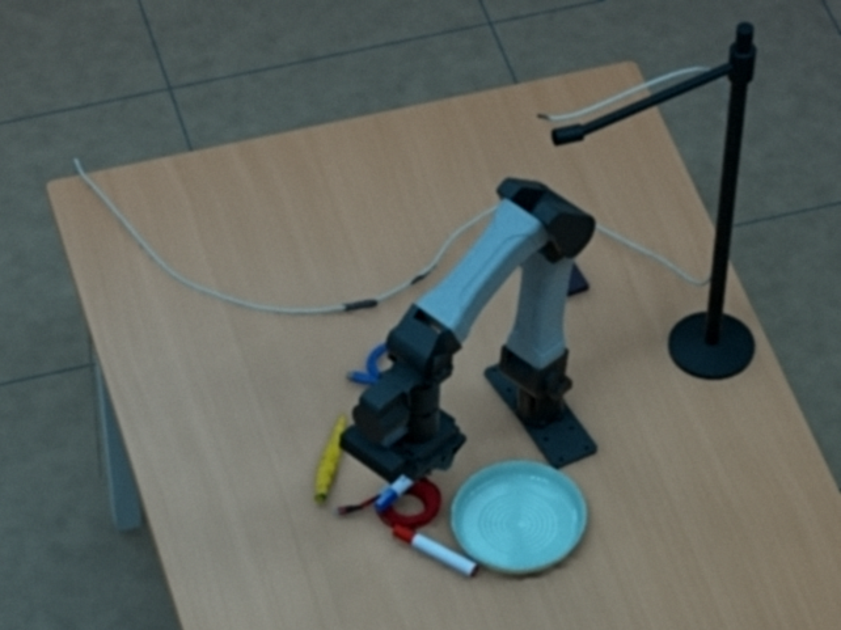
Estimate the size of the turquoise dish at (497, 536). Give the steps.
True size: about 17.9 cm
Edge pixels: (450, 517), (585, 517)
Size in the image = 585 - 450 = 135 px
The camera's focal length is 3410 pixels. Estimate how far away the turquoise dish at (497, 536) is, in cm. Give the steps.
Depth = focal length * true size / size in the image = 3410 * 17.9 / 135 = 452.1 cm
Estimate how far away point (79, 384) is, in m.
5.668
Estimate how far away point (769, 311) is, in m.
5.746
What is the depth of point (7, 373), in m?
5.685
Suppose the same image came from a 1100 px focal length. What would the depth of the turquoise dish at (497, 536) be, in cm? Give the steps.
Depth = focal length * true size / size in the image = 1100 * 17.9 / 135 = 145.9 cm
